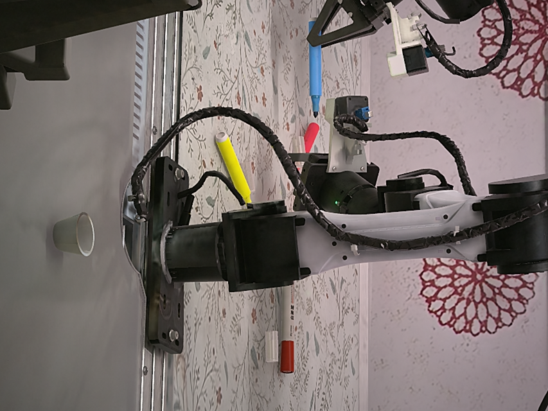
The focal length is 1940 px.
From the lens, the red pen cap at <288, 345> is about 2.4 m away.
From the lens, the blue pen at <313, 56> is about 2.4 m away.
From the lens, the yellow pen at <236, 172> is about 2.3 m away.
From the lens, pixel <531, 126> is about 2.8 m away.
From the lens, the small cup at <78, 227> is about 1.8 m away.
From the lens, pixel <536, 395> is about 2.7 m away.
